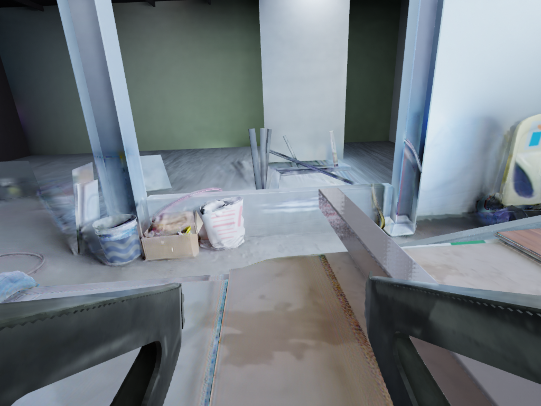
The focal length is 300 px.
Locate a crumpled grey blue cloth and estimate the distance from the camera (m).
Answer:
(13,282), 0.499 m

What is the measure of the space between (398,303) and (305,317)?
0.349 meters

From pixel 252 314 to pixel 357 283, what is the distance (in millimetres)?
167

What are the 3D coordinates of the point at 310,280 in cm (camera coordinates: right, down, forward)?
(6.2, 12.1, 46.5)

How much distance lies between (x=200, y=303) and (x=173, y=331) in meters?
0.384

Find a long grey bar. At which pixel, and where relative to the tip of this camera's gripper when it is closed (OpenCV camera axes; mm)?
(445, 238), offset (853, 144, 1384)

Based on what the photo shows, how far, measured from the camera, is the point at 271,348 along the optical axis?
0.343 metres

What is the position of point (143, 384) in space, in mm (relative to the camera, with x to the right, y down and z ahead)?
(-27, 38, 64)

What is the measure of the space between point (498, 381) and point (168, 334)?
281mm

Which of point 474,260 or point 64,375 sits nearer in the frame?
point 64,375

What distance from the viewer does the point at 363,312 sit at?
15.44 inches

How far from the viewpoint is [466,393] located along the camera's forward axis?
24.6 centimetres

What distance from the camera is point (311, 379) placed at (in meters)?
0.301

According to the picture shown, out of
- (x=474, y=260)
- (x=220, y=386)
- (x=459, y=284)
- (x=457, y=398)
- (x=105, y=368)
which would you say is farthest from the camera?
(x=474, y=260)

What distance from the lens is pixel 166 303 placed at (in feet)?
0.223

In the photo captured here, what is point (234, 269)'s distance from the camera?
0.510m

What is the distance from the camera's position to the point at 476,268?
1.560ft

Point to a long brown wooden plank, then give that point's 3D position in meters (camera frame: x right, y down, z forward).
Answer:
[523, 243], at (0.443, 0.071, 0.525)

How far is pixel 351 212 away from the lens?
59.2 centimetres

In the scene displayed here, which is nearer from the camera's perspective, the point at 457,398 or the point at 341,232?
the point at 457,398
